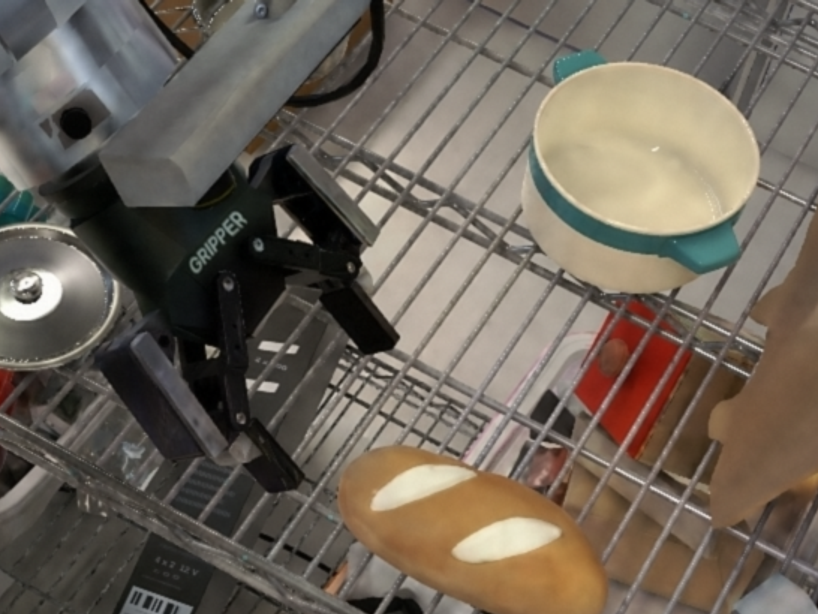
- Planning a pinch grasp on the bread roll located at (463, 551): how wide is it?
A: 0.063 metres
B: 0.023 metres
C: 0.014 metres
D: 0.038 metres
- A
- Depth comparison between the silver pot lid located at (23, 268) and the bread roll located at (463, 551): which is farther?
A: the bread roll
B: the silver pot lid
- B
- Estimate the true distance between the bread roll located at (463, 551) and the silver pot lid located at (23, 268).
A: 0.295 metres
B: 0.193 metres
- A
